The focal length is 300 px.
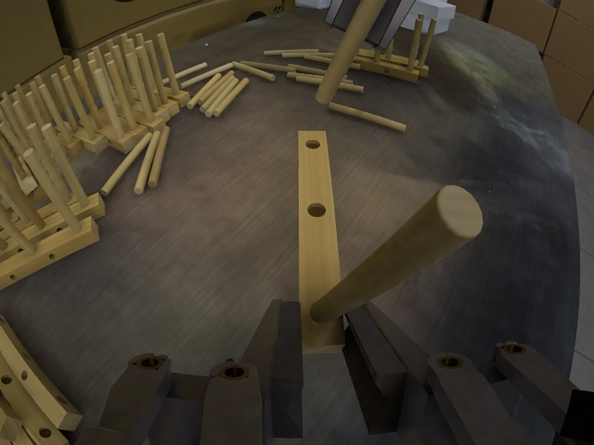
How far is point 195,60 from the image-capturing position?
0.46 meters

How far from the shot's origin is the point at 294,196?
0.833 ft

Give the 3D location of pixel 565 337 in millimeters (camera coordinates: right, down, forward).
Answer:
(216, 93, 162)

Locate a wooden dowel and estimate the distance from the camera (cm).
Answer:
(445, 209), 4.1 cm

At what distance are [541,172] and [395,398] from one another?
37.1cm

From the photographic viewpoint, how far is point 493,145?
0.31 metres

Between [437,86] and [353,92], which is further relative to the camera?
[437,86]

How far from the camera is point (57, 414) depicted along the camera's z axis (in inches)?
4.65

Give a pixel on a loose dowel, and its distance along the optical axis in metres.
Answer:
(161,152), 0.282 metres

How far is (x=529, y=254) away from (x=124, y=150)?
421 mm

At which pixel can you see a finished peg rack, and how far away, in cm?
(150, 124), 30.6 cm

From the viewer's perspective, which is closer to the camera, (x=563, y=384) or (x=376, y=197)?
(x=563, y=384)

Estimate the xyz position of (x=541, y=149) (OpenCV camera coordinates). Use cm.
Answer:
(34.1, -10.2, 31.7)

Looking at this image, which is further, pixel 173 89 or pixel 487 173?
pixel 173 89

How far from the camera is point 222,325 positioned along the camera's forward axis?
0.18m

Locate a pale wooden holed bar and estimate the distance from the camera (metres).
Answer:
(314, 231), 0.143 metres

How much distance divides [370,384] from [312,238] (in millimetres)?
76

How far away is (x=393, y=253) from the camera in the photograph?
0.178 feet

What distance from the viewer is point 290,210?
9.59 inches

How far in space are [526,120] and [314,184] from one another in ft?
1.43

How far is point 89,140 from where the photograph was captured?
0.29 m
